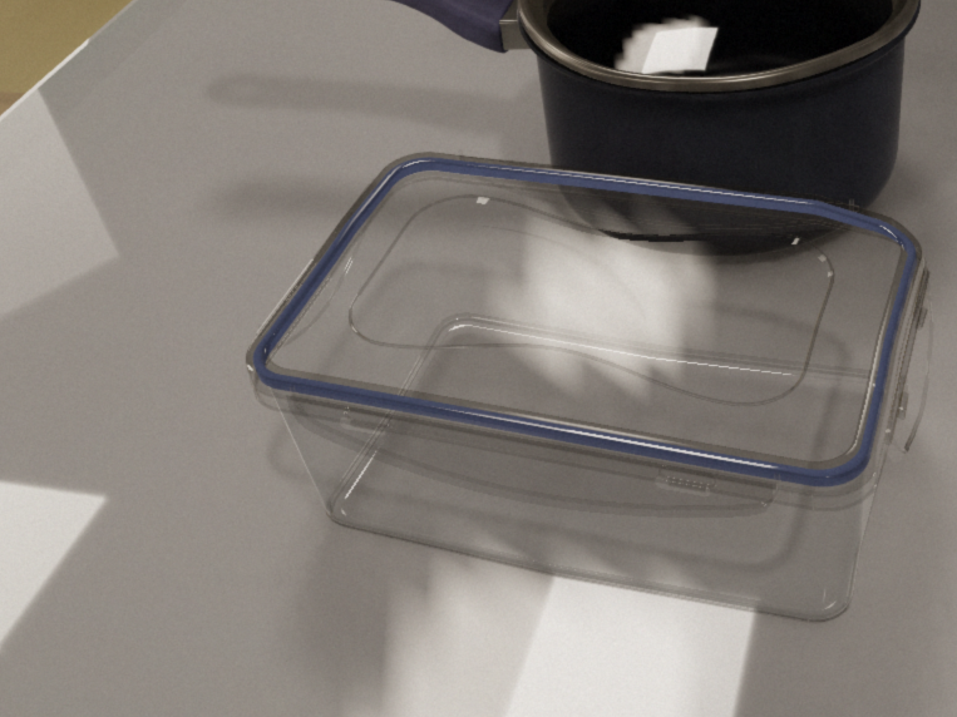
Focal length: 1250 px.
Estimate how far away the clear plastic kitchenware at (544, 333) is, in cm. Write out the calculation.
True size ~ 20.6 cm
Edges: (278, 300), (929, 381)
Apparent size = sqrt((929 - 278)**2 + (381 - 300)**2) = 656 px
Distance from the camera = focal length * true size / apparent size = 1250 * 20.6 / 656 = 39.3 cm
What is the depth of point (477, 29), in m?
0.551
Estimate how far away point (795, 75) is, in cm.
46.0
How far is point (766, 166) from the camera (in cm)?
48.7
